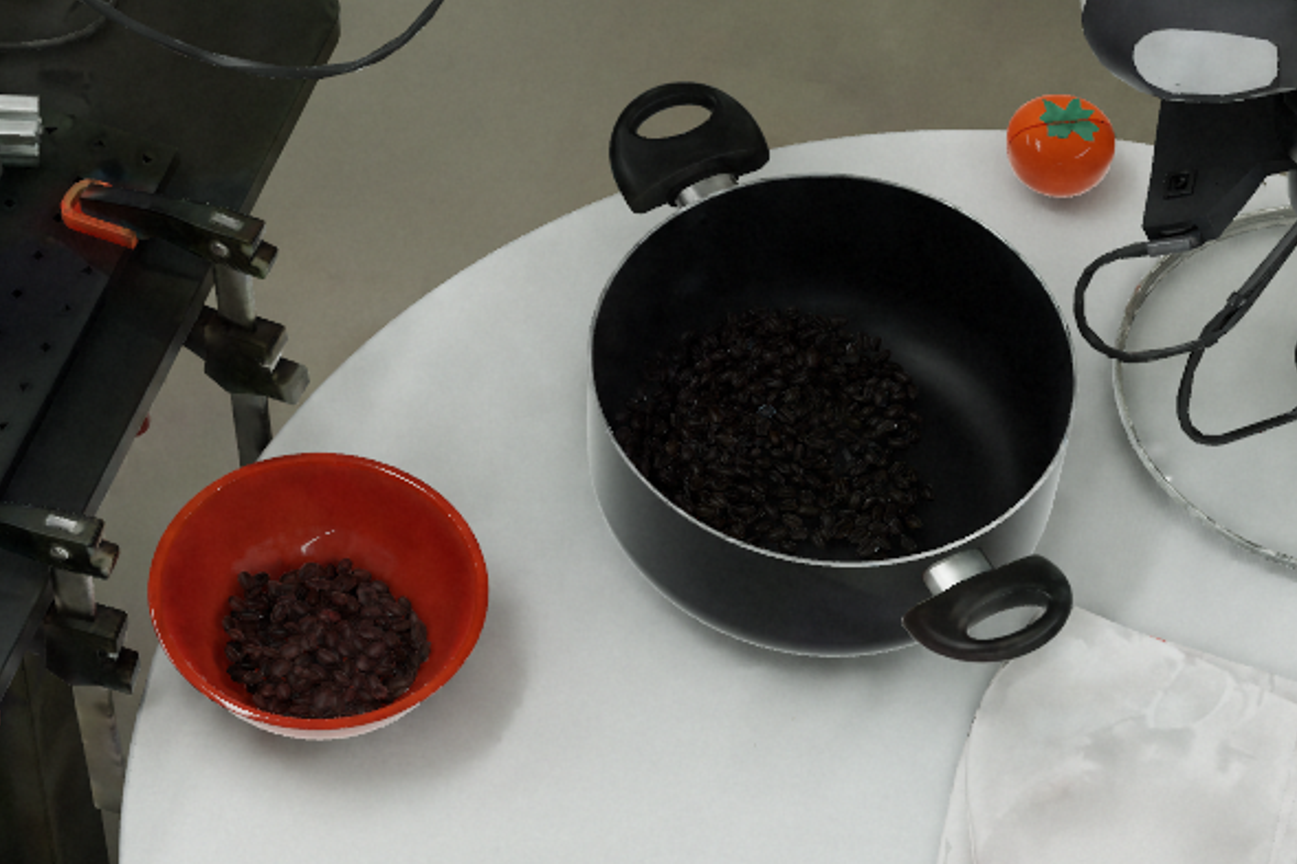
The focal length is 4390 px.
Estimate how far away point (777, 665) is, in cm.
221.2
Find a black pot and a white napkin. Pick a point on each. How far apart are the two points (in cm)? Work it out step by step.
Black pot: pixel (827, 247), depth ≈ 229.1 cm
White napkin: pixel (1071, 757), depth ≈ 219.8 cm
Gap across the image ≈ 29.7 cm
Depth gap = 229.1 − 219.8 = 9.3 cm
Straight-line distance = √(gap across the image² + depth gap²) = √(29.7² + 9.3²) = 31.1 cm
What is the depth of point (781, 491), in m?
2.261
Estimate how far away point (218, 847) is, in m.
2.115
